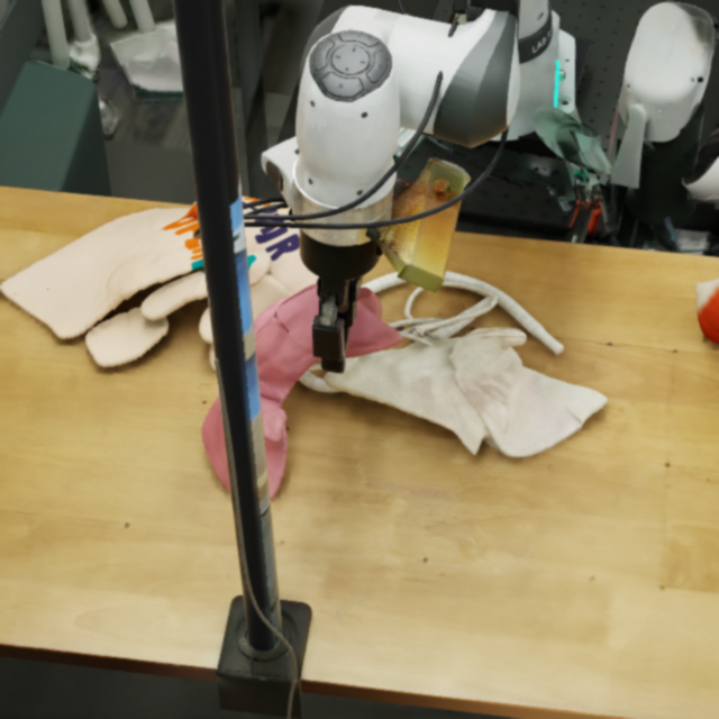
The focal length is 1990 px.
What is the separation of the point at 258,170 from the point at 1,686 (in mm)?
870

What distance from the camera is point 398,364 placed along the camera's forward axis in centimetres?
201.1

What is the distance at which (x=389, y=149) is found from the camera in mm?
1672

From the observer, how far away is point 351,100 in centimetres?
161.9

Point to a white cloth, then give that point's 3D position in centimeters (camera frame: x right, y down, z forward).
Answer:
[529, 421], at (17.1, 6.3, 199.6)

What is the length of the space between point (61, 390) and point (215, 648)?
35.9 centimetres

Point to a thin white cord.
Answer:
[416,331]

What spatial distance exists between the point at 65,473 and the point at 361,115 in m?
0.553

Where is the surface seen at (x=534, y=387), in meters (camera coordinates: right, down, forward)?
(0.177, 0.028, 2.018)

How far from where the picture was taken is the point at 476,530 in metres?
1.923

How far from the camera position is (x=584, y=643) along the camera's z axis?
6.028ft

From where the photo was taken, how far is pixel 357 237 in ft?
5.675

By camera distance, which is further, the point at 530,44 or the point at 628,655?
the point at 530,44

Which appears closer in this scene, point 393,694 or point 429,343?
point 393,694

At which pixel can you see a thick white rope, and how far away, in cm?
[508, 307], 210.2 cm

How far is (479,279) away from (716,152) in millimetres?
392

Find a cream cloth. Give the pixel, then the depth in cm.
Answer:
(84, 267), 212.1 cm

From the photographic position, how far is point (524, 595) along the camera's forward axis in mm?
1873

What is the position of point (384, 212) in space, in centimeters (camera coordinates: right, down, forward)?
(2.2, -12.8, 173.1)

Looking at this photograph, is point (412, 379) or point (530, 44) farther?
point (530, 44)

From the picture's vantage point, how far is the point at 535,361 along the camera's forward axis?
6.779ft
